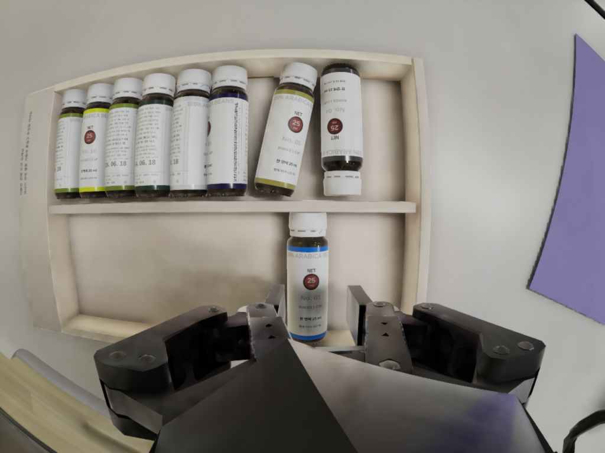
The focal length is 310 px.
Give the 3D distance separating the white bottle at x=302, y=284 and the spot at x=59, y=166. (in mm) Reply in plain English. The distance is about 180 millimeters.
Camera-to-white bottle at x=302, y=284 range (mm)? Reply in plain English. Roughly 170 millimeters.
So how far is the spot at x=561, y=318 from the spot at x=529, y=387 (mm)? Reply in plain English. Estimated: 216 millimeters.
